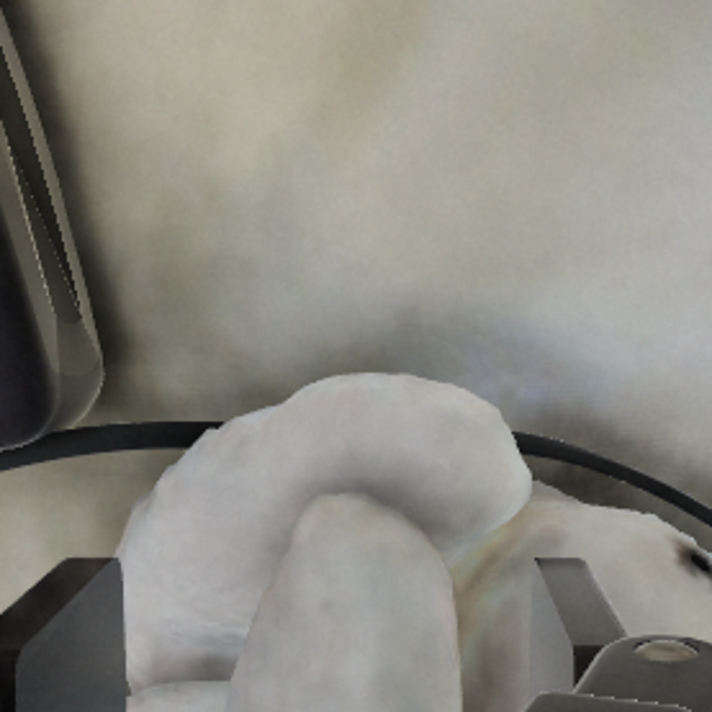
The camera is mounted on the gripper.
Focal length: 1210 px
how much do i slide the jaws over and up or down so they're lined up on the surface at (651, 93)
Measure in cm. Answer in a sentence. -> In the wrist camera view, aligning the jaws with the surface at (651, 93) takes a move of 5 centimeters right and 7 centimeters up.
What is the depth gap between the gripper fingertips and the surface at (651, 93), along the approach direction only? Measure in cm. Answer in a sentence. -> The gripper's remaining advance to be level with the surface at (651, 93) is 4 centimeters.
